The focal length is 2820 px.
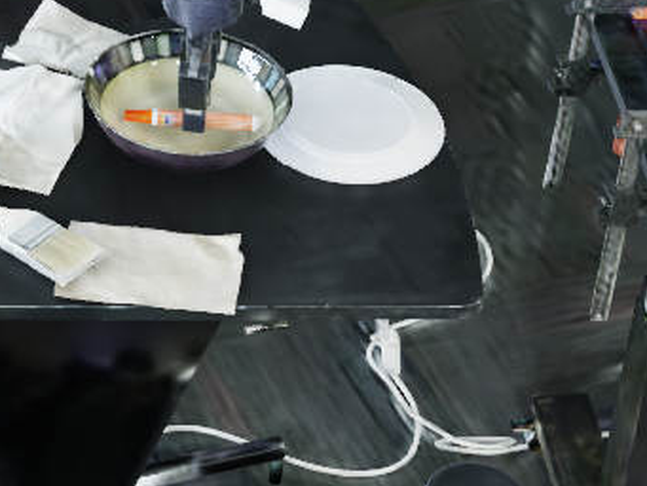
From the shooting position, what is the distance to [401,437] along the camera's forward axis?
3.498 metres

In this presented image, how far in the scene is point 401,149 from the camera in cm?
275.1

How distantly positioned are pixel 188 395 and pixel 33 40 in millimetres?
796

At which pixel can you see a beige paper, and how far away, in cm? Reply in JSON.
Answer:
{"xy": [16, 101], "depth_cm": 274.0}

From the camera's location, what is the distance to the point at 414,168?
8.995 ft

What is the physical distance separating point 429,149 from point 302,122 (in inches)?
5.01

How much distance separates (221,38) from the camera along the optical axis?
2.692 metres

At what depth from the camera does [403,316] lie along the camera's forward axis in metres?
2.594

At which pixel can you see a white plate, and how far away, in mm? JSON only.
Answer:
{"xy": [329, 122], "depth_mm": 2771}

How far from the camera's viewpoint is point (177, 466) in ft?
10.762

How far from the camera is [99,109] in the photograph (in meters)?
2.705

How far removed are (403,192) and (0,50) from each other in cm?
44.3

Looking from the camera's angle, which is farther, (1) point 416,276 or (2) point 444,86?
(2) point 444,86

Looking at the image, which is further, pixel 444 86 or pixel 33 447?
pixel 444 86

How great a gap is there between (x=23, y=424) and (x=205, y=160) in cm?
31.8

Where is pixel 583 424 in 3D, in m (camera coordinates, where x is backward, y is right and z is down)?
(-3.443, 0.317, 0.221)

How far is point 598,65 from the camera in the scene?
2.930m

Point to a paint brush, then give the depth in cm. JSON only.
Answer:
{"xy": [31, 238], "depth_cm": 258.8}

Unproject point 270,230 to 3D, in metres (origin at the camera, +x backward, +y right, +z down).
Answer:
(-2.653, -0.050, -0.012)

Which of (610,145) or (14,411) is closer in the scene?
(14,411)
